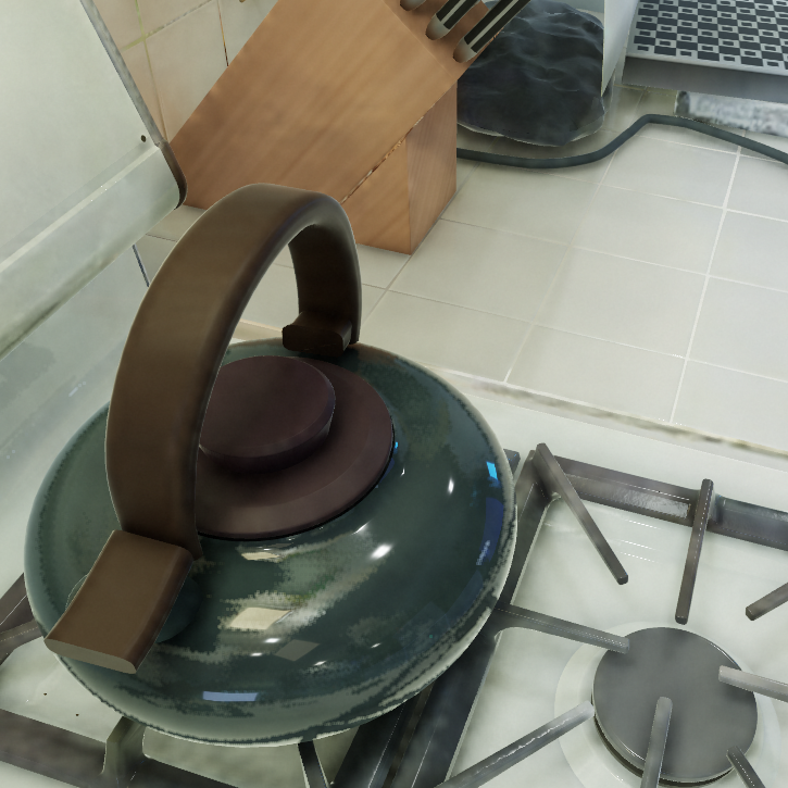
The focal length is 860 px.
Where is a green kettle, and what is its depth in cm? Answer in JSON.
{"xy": [123, 479], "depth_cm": 29.0}
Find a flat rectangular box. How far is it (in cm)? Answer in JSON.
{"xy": [683, 23], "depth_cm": 89.7}
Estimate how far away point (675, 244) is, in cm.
70.4
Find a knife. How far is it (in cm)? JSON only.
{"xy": [498, 19], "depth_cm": 54.6}
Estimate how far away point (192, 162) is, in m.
0.669
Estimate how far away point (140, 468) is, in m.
0.286
